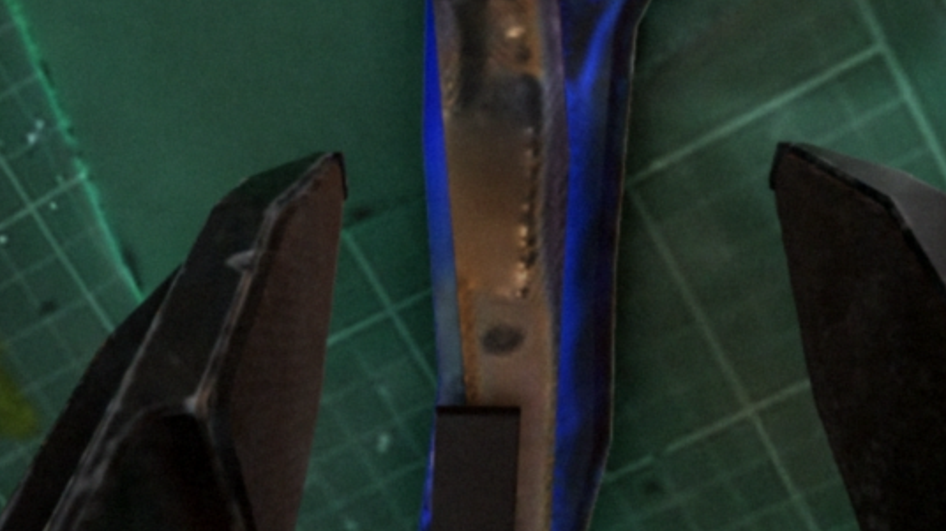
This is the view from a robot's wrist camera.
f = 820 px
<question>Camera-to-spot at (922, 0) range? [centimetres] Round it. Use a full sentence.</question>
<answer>The photo places the spot at (922, 0) at a depth of 14 cm.</answer>
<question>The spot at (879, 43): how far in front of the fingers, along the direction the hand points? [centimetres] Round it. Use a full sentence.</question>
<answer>In the gripper's forward direction, the gap from the tips to the spot at (879, 43) measures 4 cm.</answer>
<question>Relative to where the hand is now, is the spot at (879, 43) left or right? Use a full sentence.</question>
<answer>To bring the tool in line with the spot at (879, 43), nudge it right.</answer>
